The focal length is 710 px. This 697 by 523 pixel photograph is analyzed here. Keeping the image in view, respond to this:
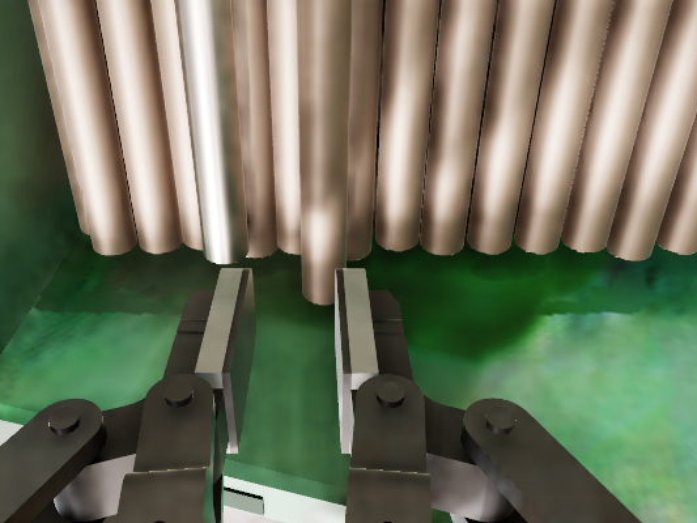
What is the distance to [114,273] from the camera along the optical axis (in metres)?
0.217

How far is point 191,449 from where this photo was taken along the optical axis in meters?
0.114

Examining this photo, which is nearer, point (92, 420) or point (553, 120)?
point (92, 420)

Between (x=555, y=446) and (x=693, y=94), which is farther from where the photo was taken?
(x=693, y=94)

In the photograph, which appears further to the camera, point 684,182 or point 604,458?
point 684,182

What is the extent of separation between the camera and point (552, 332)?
20.1 cm

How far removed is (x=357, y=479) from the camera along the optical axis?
0.104m

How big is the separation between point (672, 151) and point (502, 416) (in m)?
0.101

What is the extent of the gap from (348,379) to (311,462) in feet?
0.149

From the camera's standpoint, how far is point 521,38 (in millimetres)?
166

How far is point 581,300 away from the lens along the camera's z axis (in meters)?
0.211

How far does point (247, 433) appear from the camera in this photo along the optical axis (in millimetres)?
173

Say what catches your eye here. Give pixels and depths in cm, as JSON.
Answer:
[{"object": "metal rod", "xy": [317, 73], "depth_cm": 16.0}]

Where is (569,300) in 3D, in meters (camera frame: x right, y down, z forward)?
(0.065, 0.011, 0.211)

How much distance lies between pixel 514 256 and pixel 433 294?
0.106 ft

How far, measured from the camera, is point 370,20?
0.536ft

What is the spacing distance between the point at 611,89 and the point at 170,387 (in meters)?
0.126

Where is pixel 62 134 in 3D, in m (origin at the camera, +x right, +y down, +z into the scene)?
(-0.078, -0.035, 0.189)
